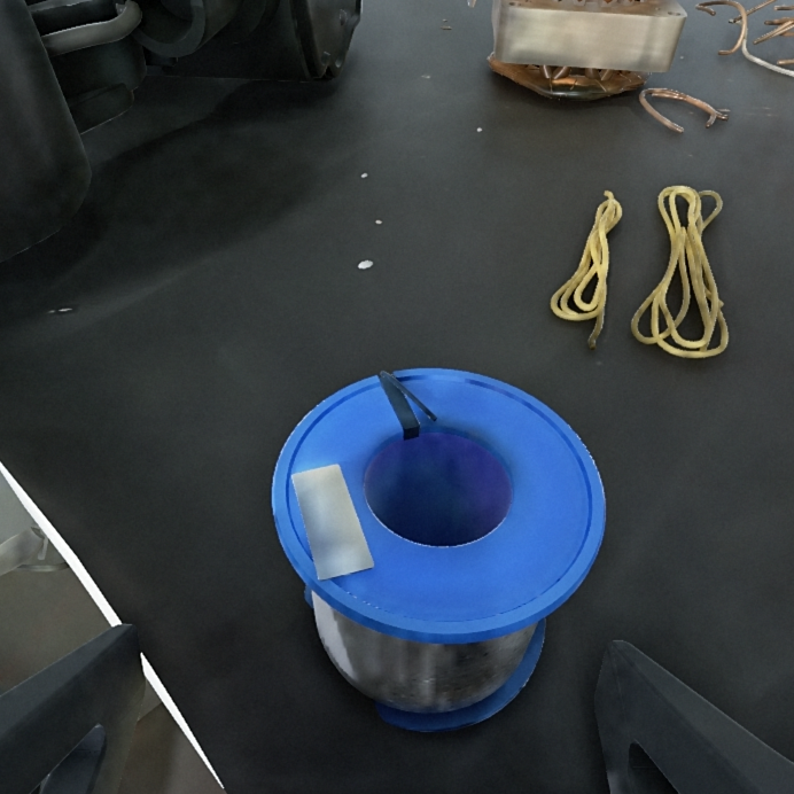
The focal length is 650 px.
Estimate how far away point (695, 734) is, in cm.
7.5
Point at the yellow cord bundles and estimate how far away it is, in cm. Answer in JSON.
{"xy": [694, 251], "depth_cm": 20.6}
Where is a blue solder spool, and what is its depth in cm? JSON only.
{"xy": [423, 557], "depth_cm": 8.8}
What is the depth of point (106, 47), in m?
0.211
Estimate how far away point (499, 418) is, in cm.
10.5
